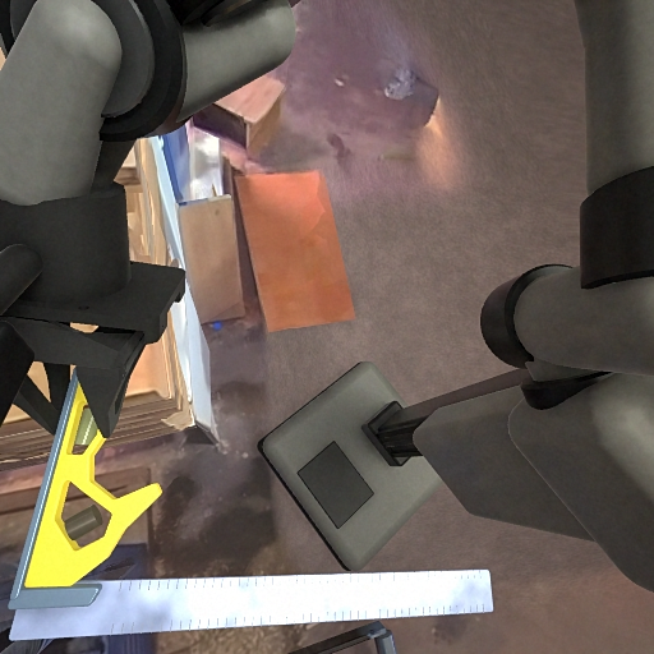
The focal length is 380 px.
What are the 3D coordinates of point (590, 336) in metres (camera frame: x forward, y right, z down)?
(0.238, 0.167, 0.006)

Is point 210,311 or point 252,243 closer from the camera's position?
point 210,311

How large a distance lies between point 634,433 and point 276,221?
151.5cm

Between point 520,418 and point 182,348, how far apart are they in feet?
2.16

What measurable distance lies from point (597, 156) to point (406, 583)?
0.30 metres

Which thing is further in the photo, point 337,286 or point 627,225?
point 337,286

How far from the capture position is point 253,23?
13.4cm

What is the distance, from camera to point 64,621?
19.9cm

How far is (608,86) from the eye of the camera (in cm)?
23.0

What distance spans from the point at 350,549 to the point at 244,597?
3.258 ft

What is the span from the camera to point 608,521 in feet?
1.03

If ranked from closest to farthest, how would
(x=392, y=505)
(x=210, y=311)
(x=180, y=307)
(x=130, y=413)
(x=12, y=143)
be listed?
1. (x=12, y=143)
2. (x=130, y=413)
3. (x=180, y=307)
4. (x=392, y=505)
5. (x=210, y=311)

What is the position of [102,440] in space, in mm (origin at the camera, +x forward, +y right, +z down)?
(231, -138, 69)

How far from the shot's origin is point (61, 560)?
0.667ft

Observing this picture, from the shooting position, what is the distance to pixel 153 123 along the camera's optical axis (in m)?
0.14

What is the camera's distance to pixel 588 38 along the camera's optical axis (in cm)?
24.8

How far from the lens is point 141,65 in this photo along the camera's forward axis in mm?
124
